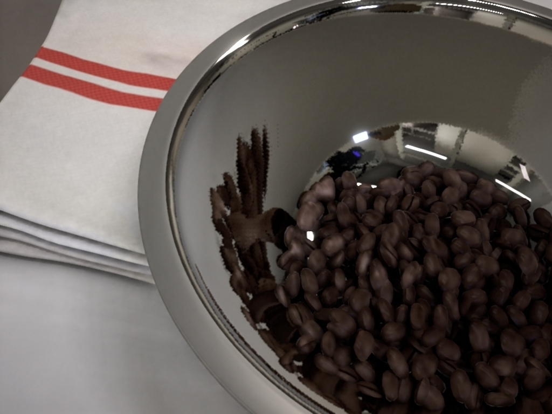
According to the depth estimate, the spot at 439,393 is 201 mm from the camera.
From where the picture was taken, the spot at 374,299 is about 221 mm away.
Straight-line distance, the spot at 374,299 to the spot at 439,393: 41 mm.
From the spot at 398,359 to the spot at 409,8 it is 141 mm.
